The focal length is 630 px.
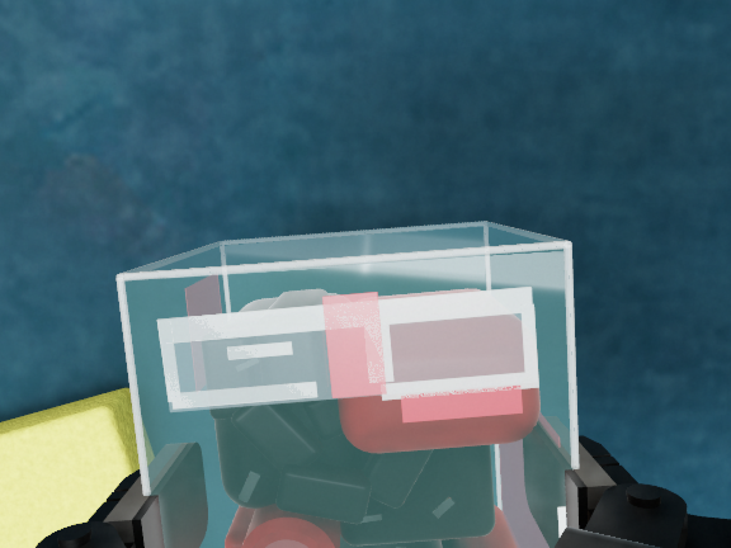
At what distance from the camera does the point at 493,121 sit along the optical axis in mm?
240

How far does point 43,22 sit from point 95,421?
0.149m

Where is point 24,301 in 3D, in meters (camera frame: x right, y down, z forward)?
(-0.134, 0.011, 0.243)

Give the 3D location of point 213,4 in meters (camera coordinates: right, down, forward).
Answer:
(-0.057, -0.101, 0.233)

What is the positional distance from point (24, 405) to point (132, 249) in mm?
77

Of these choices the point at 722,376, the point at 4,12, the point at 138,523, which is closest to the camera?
the point at 138,523

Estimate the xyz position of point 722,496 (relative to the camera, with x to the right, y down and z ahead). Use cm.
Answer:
(14.7, 9.1, 26.0)

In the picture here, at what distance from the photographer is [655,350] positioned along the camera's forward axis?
252mm

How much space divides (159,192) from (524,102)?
14.4 centimetres

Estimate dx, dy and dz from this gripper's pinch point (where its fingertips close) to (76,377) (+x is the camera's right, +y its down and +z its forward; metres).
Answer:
(-0.114, -0.004, 0.101)

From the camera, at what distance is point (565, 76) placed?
0.785 ft

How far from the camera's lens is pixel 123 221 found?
0.791ft

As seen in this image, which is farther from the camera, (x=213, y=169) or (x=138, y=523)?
(x=213, y=169)

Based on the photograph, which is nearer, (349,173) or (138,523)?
(138,523)

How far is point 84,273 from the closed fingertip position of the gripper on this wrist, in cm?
15.3

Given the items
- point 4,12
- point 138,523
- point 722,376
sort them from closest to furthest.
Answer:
point 138,523
point 4,12
point 722,376

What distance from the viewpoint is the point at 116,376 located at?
0.248m

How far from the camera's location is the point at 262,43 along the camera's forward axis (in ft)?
0.771

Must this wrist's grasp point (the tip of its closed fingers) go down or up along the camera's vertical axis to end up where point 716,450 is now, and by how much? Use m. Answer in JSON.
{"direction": "down", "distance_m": 0.027}

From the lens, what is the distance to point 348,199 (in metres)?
0.242

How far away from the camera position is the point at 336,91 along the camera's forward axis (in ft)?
0.780

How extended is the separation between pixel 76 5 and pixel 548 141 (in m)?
0.185

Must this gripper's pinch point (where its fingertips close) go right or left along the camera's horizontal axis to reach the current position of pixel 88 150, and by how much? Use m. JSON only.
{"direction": "left", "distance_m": 0.105}

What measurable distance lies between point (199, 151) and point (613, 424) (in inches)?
7.74

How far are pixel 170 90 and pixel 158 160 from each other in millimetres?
27

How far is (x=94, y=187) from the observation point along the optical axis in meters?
0.239
